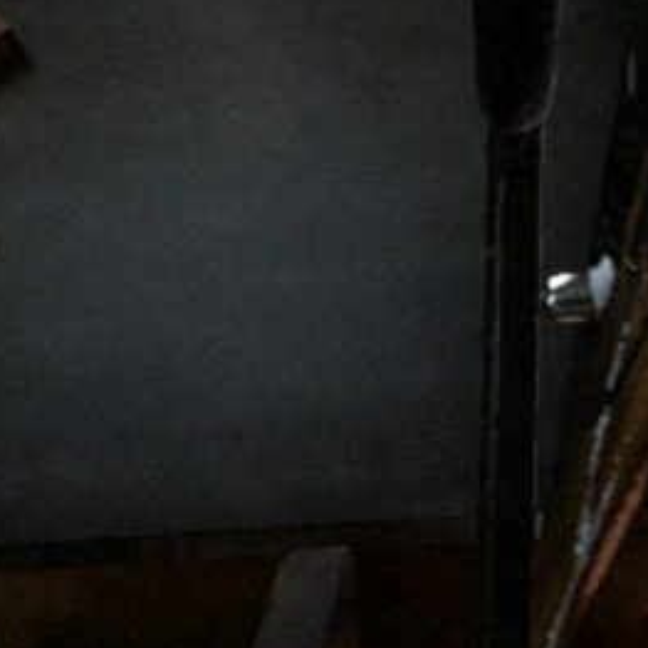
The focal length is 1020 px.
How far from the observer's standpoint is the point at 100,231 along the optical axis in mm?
493

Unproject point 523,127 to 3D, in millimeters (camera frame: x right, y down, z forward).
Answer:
(18, -18, 89)

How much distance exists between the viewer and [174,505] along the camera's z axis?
1.436 ft

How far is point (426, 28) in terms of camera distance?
1.690 ft

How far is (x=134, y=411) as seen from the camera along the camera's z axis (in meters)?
0.46

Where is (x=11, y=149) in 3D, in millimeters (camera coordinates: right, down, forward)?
(-149, -86, 519)

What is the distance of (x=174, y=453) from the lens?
44.6 centimetres

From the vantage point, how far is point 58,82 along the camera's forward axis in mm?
532

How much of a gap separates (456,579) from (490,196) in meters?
0.77

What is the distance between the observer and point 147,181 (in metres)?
0.50

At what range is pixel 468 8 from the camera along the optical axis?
51.7 centimetres

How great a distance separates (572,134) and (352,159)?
0.11m

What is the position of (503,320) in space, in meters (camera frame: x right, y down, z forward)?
(0.020, 0.000, 0.116)

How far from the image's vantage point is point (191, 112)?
513 mm
